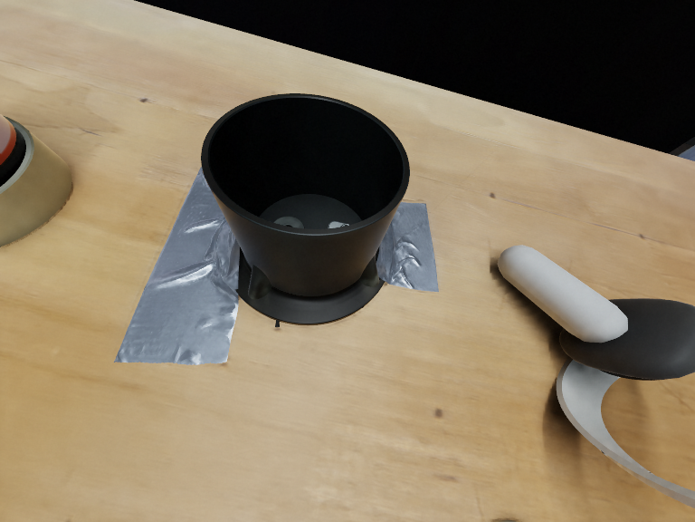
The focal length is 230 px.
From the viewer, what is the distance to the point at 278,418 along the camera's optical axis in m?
0.10

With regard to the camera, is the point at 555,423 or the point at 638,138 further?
the point at 638,138

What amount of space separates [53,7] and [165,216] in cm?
28.5

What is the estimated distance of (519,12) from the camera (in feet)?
1.22

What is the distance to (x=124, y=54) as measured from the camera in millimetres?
205

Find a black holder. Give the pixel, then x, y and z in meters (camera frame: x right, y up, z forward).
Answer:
(262,137), at (-0.041, 0.060, 0.113)

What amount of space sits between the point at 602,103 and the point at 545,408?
0.62 meters

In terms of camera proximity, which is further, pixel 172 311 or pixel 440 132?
pixel 440 132

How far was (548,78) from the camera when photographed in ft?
1.37

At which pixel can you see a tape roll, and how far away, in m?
[26,207], 0.120 m

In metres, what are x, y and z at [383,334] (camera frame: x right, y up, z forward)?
(0.020, -0.041, 0.129)

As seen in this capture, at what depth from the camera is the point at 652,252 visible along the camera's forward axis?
0.19 meters

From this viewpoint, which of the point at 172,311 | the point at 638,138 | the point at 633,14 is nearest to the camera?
the point at 172,311

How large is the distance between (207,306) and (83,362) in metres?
0.05

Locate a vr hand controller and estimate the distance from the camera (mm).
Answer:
(591, 325), 114 mm

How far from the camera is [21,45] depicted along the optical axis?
191 mm

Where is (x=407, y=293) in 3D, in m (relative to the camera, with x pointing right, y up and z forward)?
(0.037, -0.020, 0.142)

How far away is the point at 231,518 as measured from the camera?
3.50 inches

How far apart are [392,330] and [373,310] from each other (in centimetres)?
1.5

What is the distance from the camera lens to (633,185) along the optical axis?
0.23m
